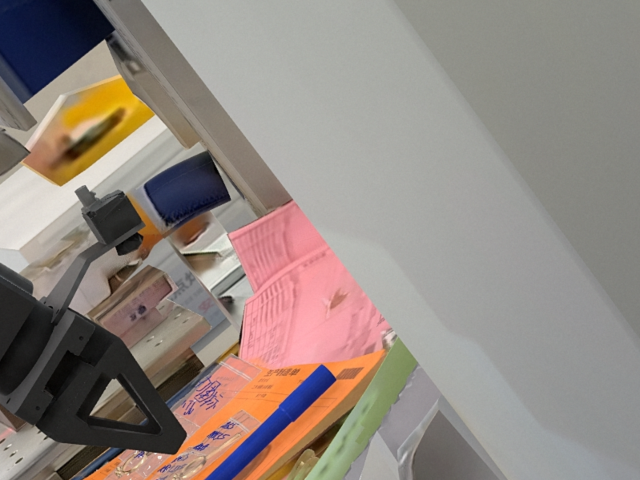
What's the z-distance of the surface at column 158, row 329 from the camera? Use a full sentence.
The surface at column 158, row 329 is at a depth of 1.61 meters.

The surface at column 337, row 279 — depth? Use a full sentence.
In this image, the depth of the surface at column 337, row 279 is roughly 1.50 meters.

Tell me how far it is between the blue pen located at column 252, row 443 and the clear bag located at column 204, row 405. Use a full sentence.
The real-world distance between the blue pen located at column 252, row 443 and the clear bag located at column 204, row 405 is approximately 0.14 meters.

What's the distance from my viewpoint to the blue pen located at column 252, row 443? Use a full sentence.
The blue pen located at column 252, row 443 appears at a camera distance of 1.32 meters.

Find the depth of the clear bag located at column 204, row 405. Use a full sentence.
The depth of the clear bag located at column 204, row 405 is 1.46 meters.

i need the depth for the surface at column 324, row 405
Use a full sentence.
Measured from the camera, the surface at column 324, row 405 is 1.32 meters away.

